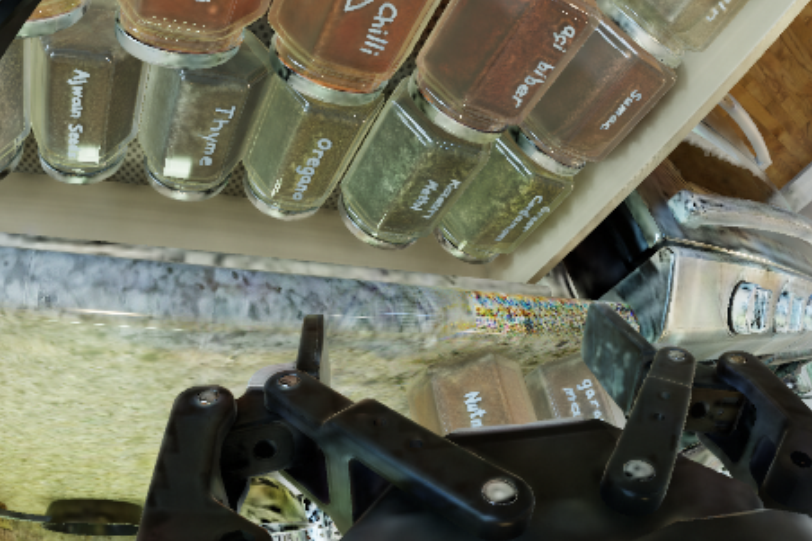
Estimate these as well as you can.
* **the spot at (207,195) left/right from fingers (millimetres; positive means right):** -120
* **lateral correction for the spot at (31,218) (millimetres; positive means right):** -248
* **tool tip to the spot at (31,218) along axis (millimetres):** 125
* **fingertip plane to the spot at (207,195) (millimetres):** 128
* **the spot at (31,218) vertical misalignment, end effector frame (millimetres; positive means down):** -19
